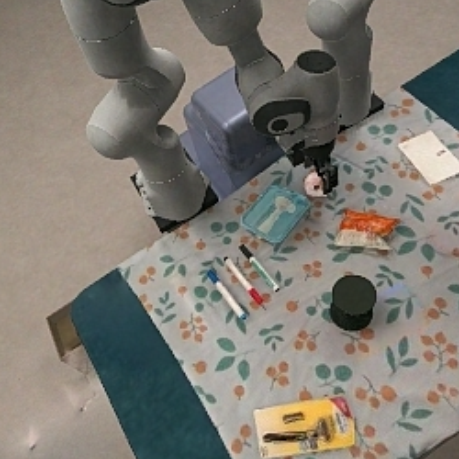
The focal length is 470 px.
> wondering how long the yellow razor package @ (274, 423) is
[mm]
188mm
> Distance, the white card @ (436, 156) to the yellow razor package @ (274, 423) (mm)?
737mm
